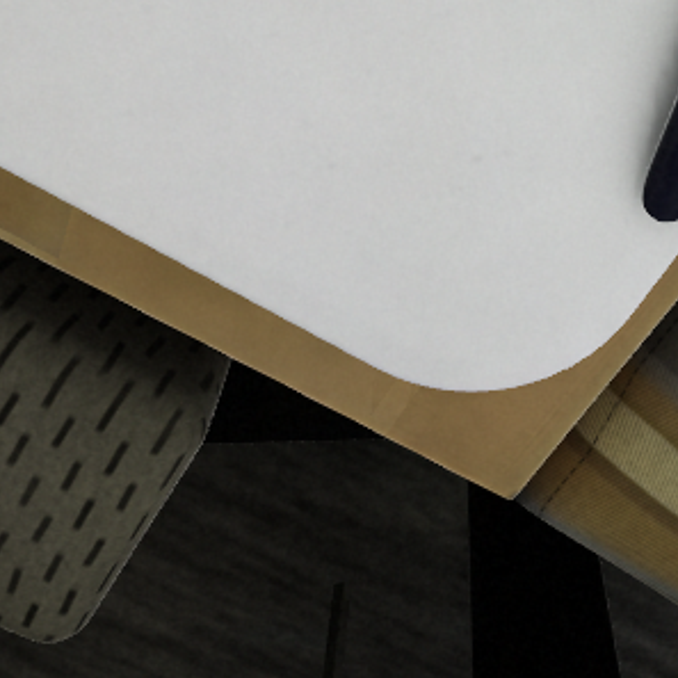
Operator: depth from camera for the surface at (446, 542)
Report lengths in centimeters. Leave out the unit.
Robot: 116.5
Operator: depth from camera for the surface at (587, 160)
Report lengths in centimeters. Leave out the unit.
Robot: 27.2
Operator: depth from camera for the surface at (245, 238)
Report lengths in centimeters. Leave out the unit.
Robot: 28.8
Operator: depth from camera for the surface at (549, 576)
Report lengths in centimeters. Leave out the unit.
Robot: 72.9
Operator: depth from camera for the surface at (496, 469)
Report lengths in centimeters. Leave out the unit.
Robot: 36.0
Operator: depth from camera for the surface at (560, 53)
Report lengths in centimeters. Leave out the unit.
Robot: 26.2
